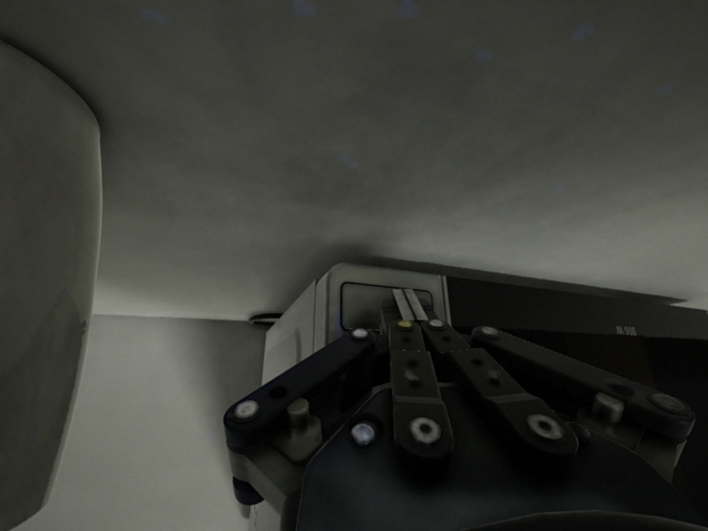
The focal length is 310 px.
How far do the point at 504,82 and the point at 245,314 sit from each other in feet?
1.26

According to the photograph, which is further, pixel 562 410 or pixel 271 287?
pixel 271 287

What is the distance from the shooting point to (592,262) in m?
0.23

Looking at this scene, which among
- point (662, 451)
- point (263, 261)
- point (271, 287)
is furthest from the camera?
point (271, 287)

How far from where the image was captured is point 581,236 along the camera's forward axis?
0.606 feet

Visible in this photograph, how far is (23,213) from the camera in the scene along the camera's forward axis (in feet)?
0.22

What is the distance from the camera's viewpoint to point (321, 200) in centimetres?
14.5

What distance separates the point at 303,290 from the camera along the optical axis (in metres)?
0.29

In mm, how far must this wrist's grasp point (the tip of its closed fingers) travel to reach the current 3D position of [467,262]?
85

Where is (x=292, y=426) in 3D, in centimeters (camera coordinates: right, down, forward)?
(-1.6, 4.2, 8.2)

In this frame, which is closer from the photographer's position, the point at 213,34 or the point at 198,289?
the point at 213,34

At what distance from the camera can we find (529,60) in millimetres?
81

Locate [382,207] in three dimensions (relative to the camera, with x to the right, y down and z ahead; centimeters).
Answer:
(1.4, -2.8, 15.1)

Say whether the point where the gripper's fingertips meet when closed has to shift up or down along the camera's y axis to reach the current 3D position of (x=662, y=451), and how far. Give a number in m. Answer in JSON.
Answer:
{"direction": "down", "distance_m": 0.024}

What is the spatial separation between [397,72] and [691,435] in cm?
35.1

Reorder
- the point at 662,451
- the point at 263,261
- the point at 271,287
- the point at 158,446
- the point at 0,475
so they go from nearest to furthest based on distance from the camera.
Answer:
the point at 0,475, the point at 662,451, the point at 263,261, the point at 271,287, the point at 158,446

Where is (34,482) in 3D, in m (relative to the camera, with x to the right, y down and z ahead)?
(-0.066, 0.044, 0.064)

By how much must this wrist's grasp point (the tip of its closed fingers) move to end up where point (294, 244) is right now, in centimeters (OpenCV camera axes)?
(-6.2, -3.5, 2.4)

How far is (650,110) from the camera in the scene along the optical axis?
0.10 meters

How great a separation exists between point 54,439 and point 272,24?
0.347 feet

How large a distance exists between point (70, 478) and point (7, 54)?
438 mm

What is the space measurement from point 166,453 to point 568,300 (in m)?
0.45

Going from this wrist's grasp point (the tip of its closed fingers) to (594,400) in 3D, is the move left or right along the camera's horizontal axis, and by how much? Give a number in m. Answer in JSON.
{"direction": "right", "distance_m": 0.041}

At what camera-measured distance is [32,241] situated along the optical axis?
67 millimetres

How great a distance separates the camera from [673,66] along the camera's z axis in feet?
0.27

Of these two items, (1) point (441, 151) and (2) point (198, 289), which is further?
(2) point (198, 289)

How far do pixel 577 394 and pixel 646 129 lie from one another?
0.297ft
